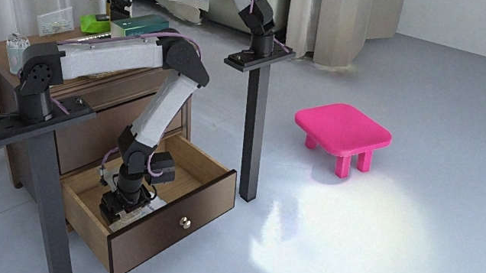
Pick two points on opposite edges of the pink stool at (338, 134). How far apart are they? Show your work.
Actual size: about 30.8 cm
Opposite edges: (305, 108), (371, 160)
Size in pixels = sqrt((371 - 305)^2 + (160 - 108)^2) = 84 px
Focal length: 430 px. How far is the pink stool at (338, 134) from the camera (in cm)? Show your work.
Depth = focal length * actual size / size in pixels = 430 * 30.8 / 84 = 157.7 cm
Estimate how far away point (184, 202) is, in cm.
107.4
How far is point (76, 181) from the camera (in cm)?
122.7
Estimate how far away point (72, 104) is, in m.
0.883
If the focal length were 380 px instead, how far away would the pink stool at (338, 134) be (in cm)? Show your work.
Depth = focal length * actual size / size in pixels = 380 * 30.8 / 84 = 139.3 cm
